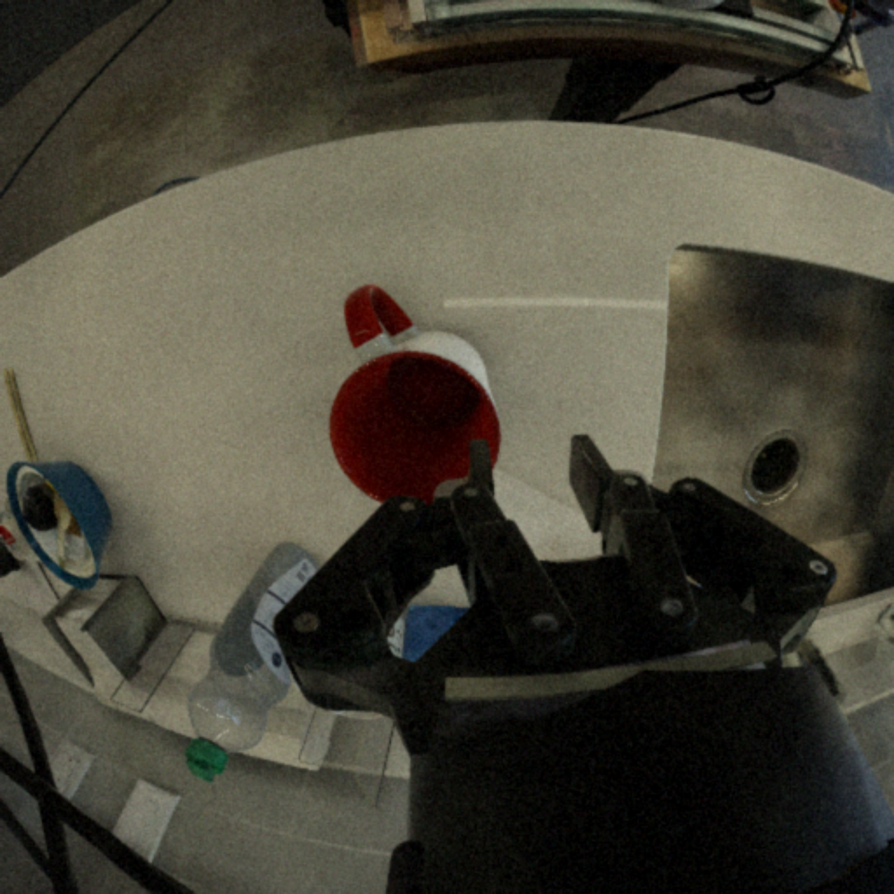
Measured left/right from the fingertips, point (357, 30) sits 123 mm left.
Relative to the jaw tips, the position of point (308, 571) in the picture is lower.
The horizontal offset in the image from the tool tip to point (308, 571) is 161 mm left.
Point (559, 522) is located 202 mm from the end effector's fingertips.
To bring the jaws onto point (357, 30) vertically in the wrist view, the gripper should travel 330 mm up.
